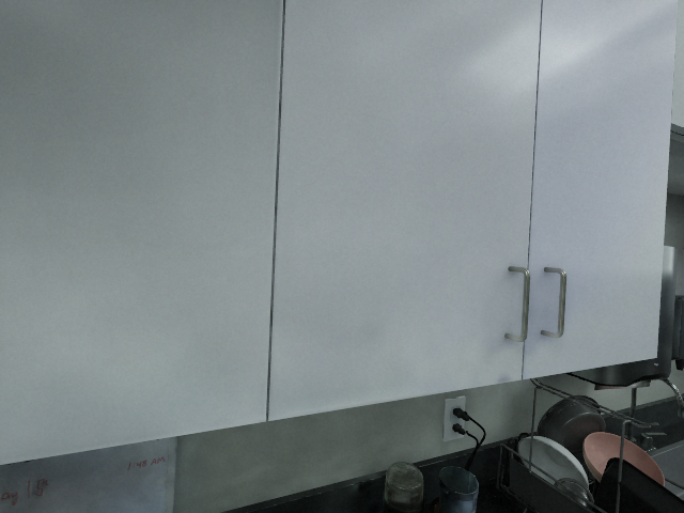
Query: Depth to the cupboards at <631, 80>, please. Give it in inches.
Result: It's about 22.9 in away.
Query: I'm trying to tell which is farther from the camera, the translucent grey cylinder at <404, 479> or point <118, 171>.
Result: The translucent grey cylinder at <404, 479> is deeper.
Query: What depth would a depth sensor at the camera report for the black dish rack at <534, 493> (inches)?
Result: Close to 28.5 in.
Query: Now find how far the cupboards at <631, 80> is from the black dish rack at <534, 493>. Give it in inches.
Result: My estimate is 35.1 in.
Query: Please identify which of point <150, 268> and point <11, 469> is nearest the camera.
Result: Point <150, 268>, by the look of it.
Query: distance from camera to point <564, 250> (inches)?
Result: About 20.7 in.
